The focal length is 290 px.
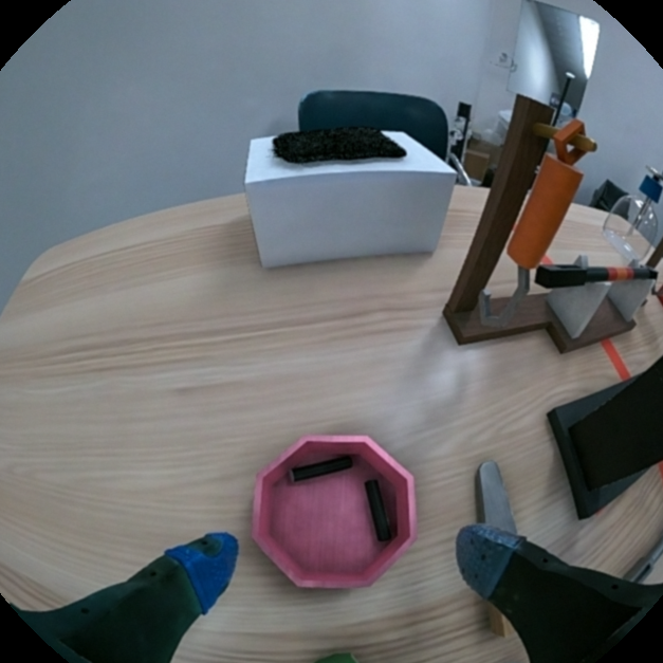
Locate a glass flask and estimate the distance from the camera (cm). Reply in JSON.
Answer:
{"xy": [625, 217], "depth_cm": 25.7}

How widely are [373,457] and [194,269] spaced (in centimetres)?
20.6

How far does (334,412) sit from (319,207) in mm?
136

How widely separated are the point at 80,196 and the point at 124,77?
10.09 inches

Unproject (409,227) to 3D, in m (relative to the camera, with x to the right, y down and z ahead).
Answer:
(0.063, -0.083, 0.219)

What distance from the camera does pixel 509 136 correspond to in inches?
3.80

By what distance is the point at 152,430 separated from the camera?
0.14 metres

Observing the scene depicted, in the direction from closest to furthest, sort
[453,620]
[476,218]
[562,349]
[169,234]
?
[453,620]
[562,349]
[169,234]
[476,218]

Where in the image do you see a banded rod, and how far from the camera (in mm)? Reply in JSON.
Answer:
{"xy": [549, 273], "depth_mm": 135}

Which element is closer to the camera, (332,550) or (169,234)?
(332,550)

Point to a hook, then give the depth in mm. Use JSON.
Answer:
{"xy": [566, 180], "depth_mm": 78}

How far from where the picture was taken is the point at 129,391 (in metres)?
0.16

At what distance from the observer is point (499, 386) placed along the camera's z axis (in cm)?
16.3

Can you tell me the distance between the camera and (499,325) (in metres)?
0.15

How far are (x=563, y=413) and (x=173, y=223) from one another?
0.39 m

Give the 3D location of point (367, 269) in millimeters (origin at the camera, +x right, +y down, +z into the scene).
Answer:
(29, -50, 228)

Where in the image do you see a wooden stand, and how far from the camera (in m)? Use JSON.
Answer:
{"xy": [520, 153], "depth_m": 0.097}

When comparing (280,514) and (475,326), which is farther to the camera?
(475,326)

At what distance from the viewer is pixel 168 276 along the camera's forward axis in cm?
22.3

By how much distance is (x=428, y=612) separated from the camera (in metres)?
0.09

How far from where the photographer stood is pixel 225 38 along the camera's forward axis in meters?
0.39

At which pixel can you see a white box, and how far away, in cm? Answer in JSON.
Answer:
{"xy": [346, 196], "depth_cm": 18.7}
